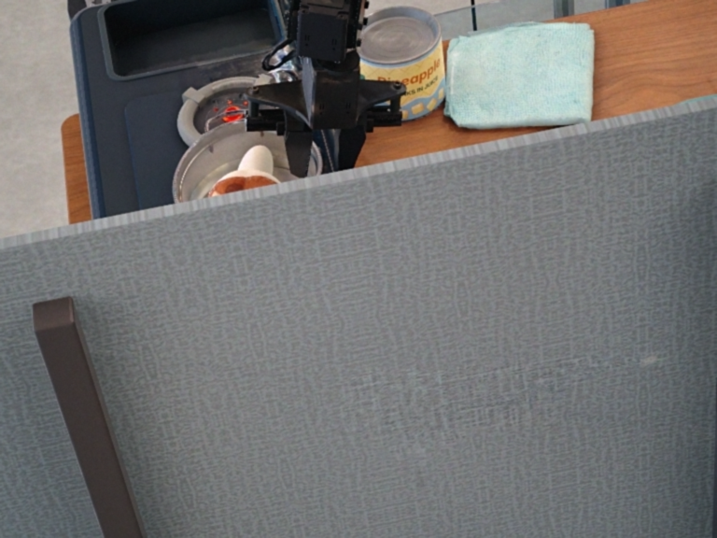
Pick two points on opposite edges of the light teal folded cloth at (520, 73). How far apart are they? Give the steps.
Real span ≈ 10.8 cm
Edges: (446, 77), (593, 70)
Span in pixels = √((593 - 446)² + (77 - 70)²) = 147 px
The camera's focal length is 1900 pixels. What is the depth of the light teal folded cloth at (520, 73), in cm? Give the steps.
Depth = focal length × real span / span in pixels = 1900 × 10.8 / 147 = 139.6 cm
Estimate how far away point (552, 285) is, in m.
1.04
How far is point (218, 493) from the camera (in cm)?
111.8
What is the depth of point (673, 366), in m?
1.11
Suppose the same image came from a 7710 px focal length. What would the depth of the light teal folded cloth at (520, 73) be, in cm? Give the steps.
Depth = focal length × real span / span in pixels = 7710 × 10.8 / 147 = 566.4 cm
